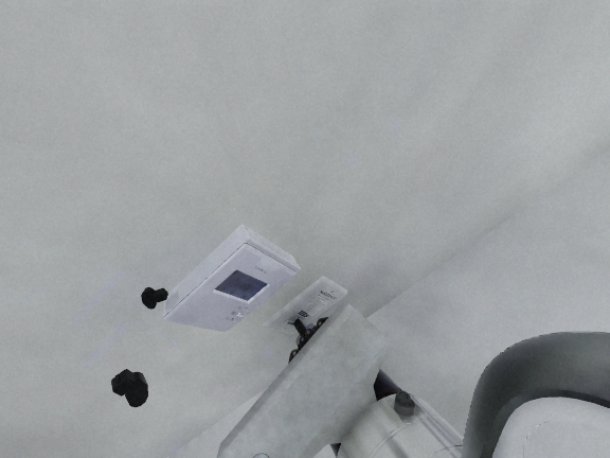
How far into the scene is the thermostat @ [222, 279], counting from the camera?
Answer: Its depth is about 20.3 cm.
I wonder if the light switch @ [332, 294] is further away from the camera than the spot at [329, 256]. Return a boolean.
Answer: true
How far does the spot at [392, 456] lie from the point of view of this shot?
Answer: Estimated at 14.2 cm.
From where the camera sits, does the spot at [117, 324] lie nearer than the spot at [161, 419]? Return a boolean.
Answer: true
